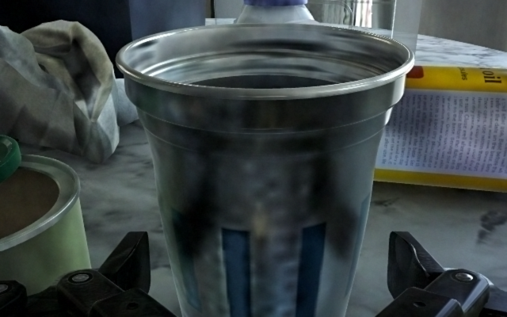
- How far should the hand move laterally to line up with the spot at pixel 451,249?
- Right 10.4 cm
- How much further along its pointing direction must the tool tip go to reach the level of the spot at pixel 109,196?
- Approx. 13.4 cm
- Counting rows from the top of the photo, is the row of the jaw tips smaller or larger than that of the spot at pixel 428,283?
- Smaller
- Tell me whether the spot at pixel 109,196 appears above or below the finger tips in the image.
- Above
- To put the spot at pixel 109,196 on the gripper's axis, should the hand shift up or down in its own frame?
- Down
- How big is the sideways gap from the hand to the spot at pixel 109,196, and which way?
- Left 10.0 cm
